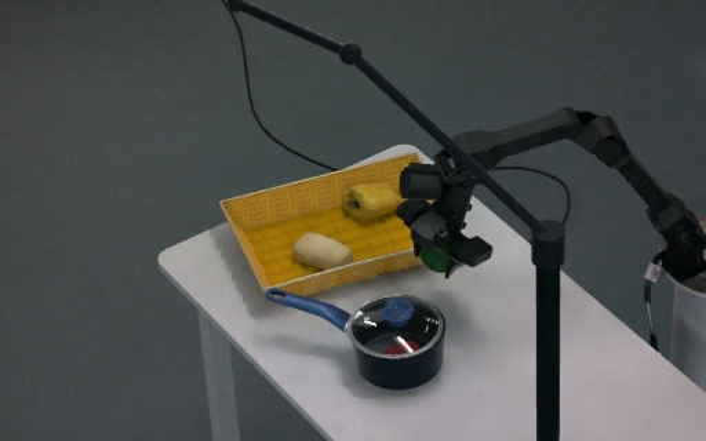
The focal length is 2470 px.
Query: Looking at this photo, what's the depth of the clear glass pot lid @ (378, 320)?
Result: Roughly 4.39 m.
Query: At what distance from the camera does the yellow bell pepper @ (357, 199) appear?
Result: Roughly 4.73 m.
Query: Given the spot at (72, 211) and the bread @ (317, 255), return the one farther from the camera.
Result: The spot at (72, 211).
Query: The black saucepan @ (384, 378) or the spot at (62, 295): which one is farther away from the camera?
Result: The spot at (62, 295).
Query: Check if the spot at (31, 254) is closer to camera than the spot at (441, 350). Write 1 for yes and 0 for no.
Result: 0
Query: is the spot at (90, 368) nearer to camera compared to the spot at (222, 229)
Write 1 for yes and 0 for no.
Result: 0
